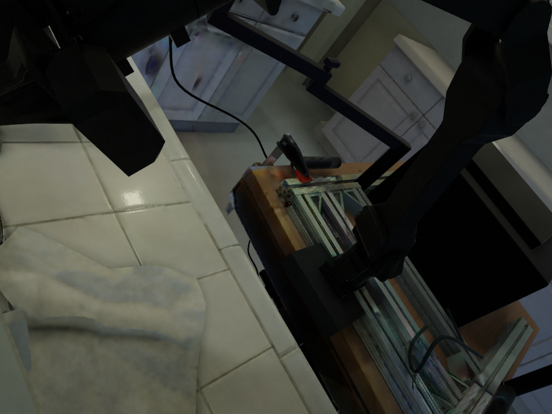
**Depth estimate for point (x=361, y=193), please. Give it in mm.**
About 895 millimeters.

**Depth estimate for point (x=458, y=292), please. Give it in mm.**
About 842 millimeters.

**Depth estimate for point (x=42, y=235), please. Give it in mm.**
About 403 millimeters.

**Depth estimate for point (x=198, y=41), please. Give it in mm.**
About 1642 millimeters.

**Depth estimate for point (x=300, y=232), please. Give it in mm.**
About 732 millimeters.

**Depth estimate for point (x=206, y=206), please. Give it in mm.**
About 564 millimeters.

